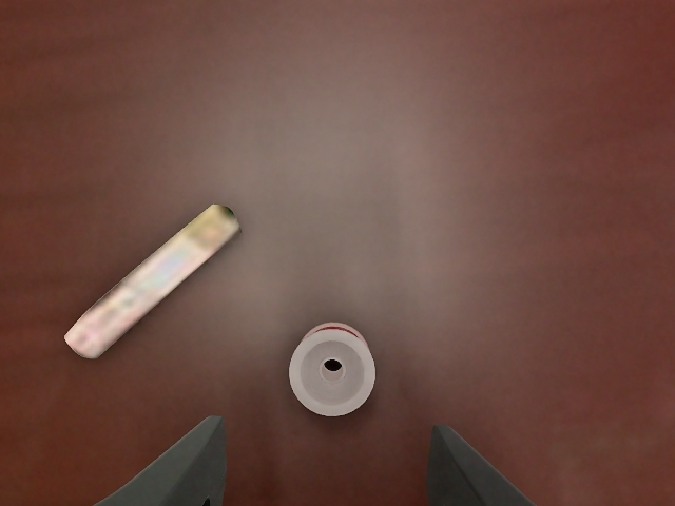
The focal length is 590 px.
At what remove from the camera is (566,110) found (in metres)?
0.186

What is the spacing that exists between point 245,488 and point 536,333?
0.101m

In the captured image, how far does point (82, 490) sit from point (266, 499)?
5.7cm

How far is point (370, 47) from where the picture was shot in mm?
188

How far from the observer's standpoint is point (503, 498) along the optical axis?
80mm

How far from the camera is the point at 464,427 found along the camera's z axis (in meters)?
0.182

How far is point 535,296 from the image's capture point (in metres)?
0.184

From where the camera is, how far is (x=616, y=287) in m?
0.184

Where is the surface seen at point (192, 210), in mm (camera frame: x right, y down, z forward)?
(-46, -14, 186)

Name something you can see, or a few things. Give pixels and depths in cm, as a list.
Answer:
- white rod (216, 232): 17.8 cm
- red thread spool (328, 345): 16.1 cm

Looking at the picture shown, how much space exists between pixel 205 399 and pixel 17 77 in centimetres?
12.0

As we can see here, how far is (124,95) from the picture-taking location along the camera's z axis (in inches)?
7.39

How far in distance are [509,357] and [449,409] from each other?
0.024 m

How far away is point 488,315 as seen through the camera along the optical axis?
0.184 m

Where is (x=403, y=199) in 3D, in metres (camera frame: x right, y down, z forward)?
(0.021, -0.017, 0.185)
